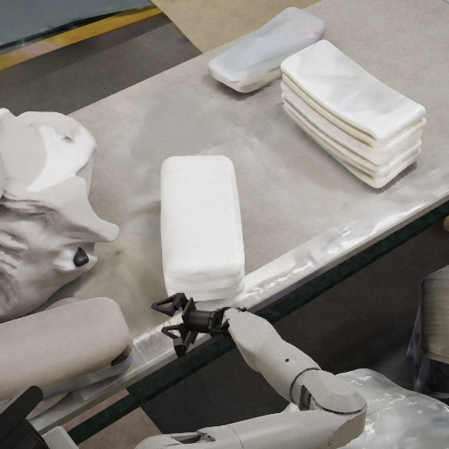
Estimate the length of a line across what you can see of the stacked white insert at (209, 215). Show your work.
Real size ≈ 22.6 cm
Opposite edges: (160, 220), (240, 213)
Size in the image = sqrt((240 - 160)^2 + (220 - 213)^2) = 80 px
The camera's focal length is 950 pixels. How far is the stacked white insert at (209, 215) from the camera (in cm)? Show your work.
Depth = focal length * real size / size in the image = 950 * 22.6 / 80 = 268.4 cm
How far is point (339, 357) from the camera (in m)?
3.442
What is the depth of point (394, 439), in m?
2.864
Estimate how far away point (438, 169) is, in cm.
303.9
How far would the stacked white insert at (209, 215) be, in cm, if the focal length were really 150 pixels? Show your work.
Depth = focal length * real size / size in the image = 150 * 22.6 / 80 = 42.4 cm
